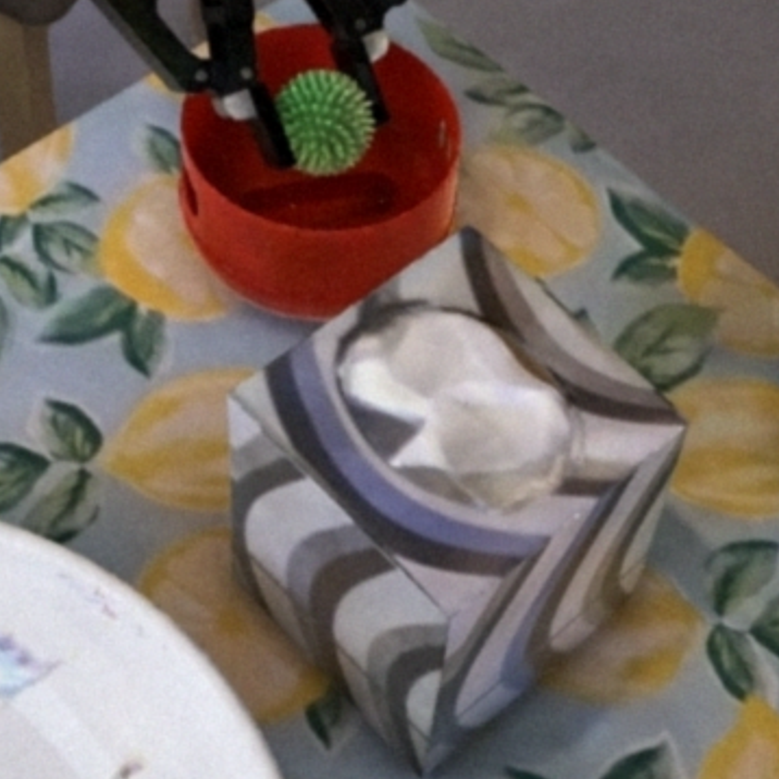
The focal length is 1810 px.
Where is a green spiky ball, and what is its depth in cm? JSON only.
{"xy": [327, 133], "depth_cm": 73.8}
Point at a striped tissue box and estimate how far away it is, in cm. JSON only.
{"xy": [447, 464], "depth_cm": 59.3}
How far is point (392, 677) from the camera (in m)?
0.627
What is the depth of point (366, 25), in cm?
74.3
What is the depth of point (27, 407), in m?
0.749
